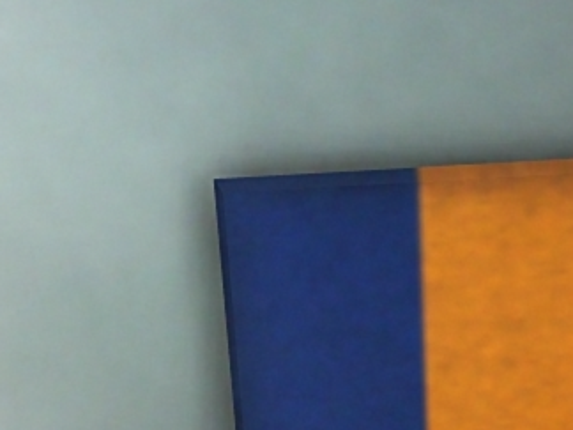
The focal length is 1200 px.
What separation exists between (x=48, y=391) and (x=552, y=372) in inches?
2.54

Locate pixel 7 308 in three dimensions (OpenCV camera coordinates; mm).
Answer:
(-35, 12, 154)

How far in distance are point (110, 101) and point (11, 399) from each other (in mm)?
42

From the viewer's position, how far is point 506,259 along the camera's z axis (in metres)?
0.145

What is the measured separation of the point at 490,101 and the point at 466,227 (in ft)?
0.050

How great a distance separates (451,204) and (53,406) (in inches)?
2.30

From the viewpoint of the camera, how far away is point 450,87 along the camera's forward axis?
14.3 cm

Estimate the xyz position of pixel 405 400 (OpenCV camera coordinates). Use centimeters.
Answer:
(1.5, 2.3, 15.1)

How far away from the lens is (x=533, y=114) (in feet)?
0.473

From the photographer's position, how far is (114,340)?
15.5cm

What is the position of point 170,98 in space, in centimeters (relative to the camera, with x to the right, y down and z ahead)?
(-1.4, -1.4, 14.4)

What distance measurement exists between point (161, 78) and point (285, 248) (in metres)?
0.025

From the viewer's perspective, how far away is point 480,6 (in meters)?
0.140

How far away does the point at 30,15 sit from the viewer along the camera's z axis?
5.57 inches

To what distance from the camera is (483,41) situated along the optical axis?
0.141 meters

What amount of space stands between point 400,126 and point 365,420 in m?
0.038

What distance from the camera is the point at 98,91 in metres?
0.144

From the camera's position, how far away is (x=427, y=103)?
0.472ft
